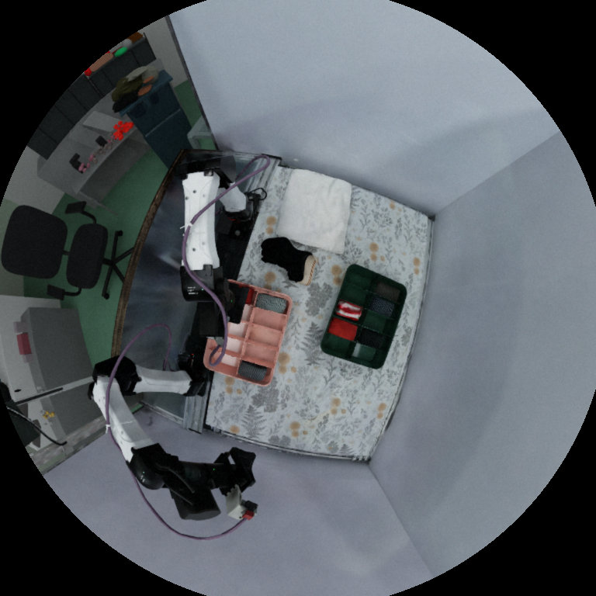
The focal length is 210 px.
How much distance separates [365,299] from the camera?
0.762 m

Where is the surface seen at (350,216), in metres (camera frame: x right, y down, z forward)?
(0.205, -0.321, 0.784)

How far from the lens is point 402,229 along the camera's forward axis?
2.604 feet

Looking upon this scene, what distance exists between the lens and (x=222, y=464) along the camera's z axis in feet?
1.106

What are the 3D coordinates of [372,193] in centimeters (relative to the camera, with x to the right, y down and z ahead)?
(31.3, -44.0, 79.6)

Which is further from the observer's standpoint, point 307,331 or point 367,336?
point 307,331

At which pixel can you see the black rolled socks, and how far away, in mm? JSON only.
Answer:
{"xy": [375, 340], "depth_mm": 697}

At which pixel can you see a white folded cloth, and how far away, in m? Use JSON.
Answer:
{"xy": [320, 207], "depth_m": 0.758}

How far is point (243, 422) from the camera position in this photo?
2.356ft

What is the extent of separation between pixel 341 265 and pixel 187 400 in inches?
31.63

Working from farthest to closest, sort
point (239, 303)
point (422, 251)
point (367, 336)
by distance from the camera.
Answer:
point (422, 251), point (367, 336), point (239, 303)

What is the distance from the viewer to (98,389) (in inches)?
10.61

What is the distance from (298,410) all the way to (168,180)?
113.7cm

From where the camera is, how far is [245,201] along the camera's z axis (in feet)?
1.985

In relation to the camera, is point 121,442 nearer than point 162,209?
Yes

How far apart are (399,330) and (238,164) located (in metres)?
0.960

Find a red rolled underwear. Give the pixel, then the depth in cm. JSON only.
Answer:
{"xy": [340, 329], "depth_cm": 68.5}

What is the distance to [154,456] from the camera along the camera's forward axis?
0.228 metres

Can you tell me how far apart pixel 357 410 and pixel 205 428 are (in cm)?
62.5

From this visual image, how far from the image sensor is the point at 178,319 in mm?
732

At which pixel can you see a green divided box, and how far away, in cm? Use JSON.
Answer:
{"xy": [349, 289], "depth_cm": 76.4}
